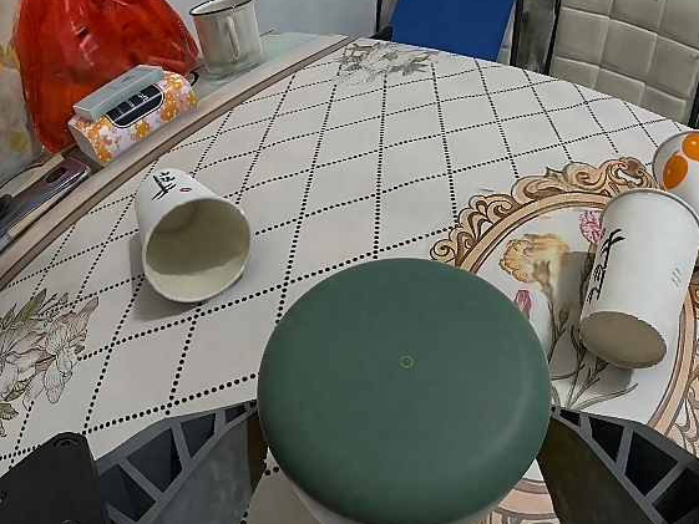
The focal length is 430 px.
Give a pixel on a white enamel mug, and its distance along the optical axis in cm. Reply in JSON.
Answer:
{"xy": [233, 30], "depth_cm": 47.5}

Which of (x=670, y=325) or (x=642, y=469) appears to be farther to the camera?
(x=670, y=325)

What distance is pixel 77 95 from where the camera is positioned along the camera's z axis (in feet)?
1.470

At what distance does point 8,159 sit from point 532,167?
62.0 cm

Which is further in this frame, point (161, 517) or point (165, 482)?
point (165, 482)

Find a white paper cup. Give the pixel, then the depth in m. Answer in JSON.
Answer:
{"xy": [646, 232], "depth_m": 0.200}

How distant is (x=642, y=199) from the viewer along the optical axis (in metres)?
0.213

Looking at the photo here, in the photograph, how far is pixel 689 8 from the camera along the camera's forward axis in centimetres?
67.6

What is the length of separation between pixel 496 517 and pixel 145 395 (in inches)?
8.16

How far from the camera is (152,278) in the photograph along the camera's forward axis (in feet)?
0.822

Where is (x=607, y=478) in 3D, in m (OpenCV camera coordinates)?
(0.044, 0.037, 0.058)

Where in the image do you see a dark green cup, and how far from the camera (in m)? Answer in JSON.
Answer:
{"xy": [454, 398], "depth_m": 0.076}

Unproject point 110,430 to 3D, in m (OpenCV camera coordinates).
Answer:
(-0.145, 0.098, 0.219)

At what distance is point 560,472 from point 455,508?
2.9 cm

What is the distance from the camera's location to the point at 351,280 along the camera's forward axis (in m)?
0.096

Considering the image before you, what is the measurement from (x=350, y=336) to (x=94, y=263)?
12.46 inches

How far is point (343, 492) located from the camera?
0.221ft

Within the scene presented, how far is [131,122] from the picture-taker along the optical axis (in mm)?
419

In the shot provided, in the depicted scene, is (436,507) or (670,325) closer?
(436,507)

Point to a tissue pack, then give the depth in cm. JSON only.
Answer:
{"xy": [121, 135], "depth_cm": 41.6}

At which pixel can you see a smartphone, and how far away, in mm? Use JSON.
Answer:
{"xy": [30, 202], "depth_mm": 380}

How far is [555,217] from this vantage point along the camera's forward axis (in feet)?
0.992
